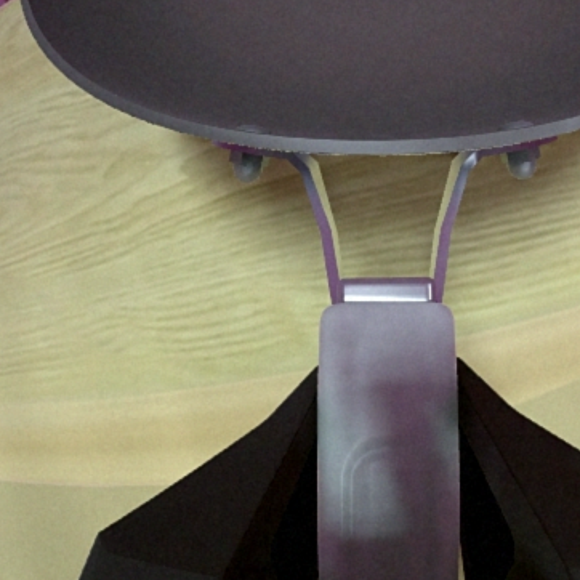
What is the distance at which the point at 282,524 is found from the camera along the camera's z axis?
9.3 centimetres

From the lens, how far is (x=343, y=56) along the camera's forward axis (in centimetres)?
18.4

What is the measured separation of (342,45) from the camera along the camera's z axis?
186mm

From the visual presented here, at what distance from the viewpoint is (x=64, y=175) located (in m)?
0.298

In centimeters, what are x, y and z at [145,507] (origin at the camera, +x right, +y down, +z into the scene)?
(-2.1, 3.0, 5.6)

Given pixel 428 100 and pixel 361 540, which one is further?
pixel 428 100

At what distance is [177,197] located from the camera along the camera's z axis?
0.273 m

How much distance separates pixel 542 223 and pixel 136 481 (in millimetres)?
303

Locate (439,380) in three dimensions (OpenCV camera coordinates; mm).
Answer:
(29, 19, 85)

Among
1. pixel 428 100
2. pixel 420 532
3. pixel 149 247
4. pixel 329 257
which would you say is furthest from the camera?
pixel 149 247

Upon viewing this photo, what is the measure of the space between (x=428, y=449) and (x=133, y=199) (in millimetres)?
254

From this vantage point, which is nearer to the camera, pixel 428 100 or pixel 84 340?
pixel 428 100

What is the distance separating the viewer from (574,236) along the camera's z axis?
214 mm

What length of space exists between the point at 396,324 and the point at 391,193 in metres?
0.168

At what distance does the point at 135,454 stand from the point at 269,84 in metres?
0.239

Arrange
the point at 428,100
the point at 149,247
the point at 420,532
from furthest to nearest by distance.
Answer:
the point at 149,247
the point at 428,100
the point at 420,532

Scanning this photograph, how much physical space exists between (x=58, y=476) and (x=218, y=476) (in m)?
0.307

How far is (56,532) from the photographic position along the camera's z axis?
0.296 metres

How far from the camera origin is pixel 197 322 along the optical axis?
266 millimetres

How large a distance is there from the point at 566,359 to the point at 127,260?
10.77 inches

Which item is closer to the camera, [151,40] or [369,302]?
[369,302]

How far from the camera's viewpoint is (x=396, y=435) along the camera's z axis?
8.3 cm

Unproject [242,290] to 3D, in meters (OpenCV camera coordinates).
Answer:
(-0.028, 0.001, 0.260)
